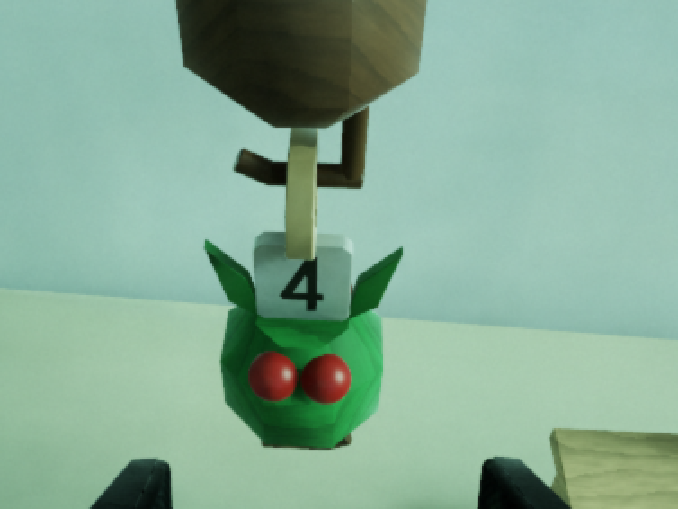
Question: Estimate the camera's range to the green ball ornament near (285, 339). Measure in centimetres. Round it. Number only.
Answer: 16

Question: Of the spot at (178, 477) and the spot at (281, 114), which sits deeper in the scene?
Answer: spot at (178, 477)

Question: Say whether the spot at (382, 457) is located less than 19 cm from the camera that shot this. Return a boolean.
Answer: false

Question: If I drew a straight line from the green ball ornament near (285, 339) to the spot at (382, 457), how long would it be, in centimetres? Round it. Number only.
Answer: 23

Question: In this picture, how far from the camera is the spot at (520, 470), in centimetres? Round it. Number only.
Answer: 13

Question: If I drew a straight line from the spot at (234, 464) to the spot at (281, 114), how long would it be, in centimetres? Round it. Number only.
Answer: 28

